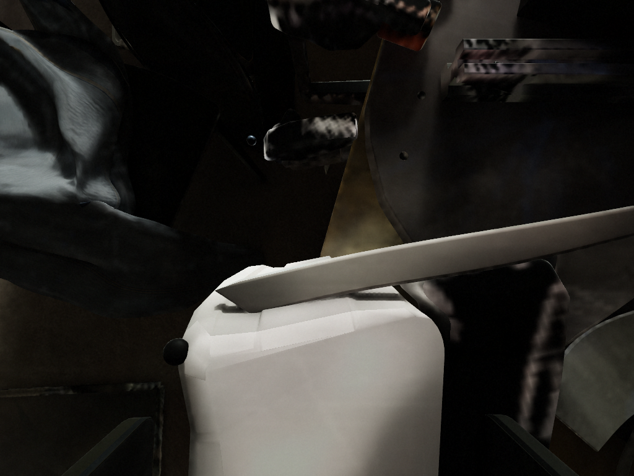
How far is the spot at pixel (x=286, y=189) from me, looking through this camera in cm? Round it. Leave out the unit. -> 89
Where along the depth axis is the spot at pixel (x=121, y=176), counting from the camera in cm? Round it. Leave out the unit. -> 37
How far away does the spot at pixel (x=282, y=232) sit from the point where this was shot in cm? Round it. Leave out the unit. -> 88
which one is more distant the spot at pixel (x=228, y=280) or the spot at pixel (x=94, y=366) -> spot at pixel (x=94, y=366)
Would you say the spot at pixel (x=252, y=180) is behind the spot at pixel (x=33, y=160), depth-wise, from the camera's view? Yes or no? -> Yes.
